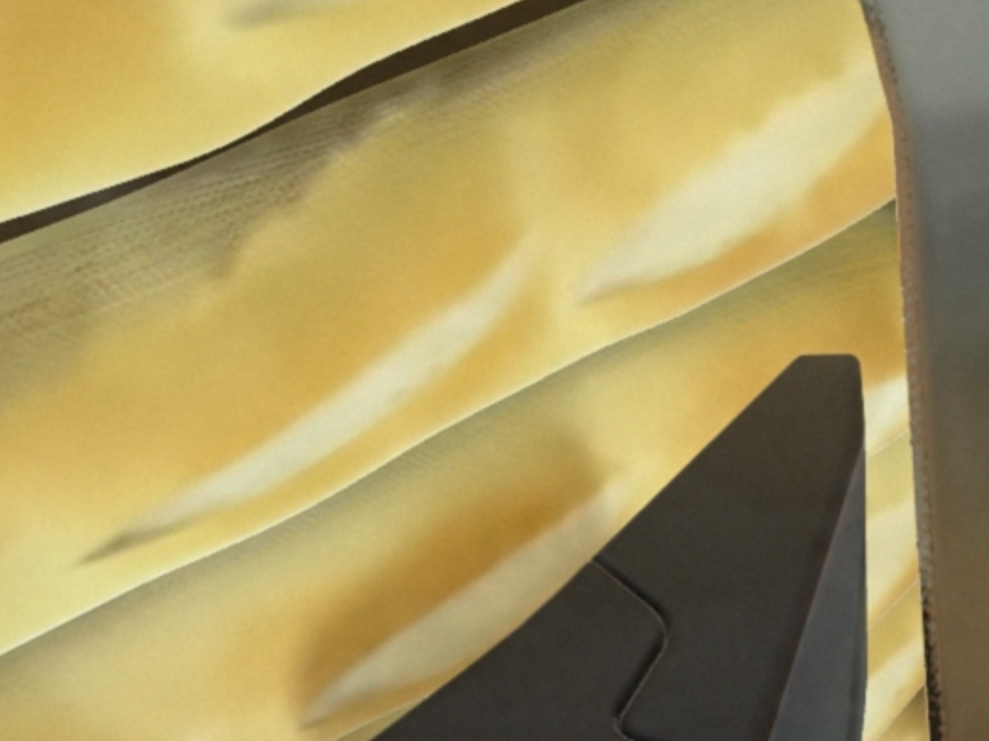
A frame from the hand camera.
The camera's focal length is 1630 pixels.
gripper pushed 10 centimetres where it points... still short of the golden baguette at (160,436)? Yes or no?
yes

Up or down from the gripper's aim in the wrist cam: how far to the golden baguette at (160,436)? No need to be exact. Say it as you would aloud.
eight centimetres down

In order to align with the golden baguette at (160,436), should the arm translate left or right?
left

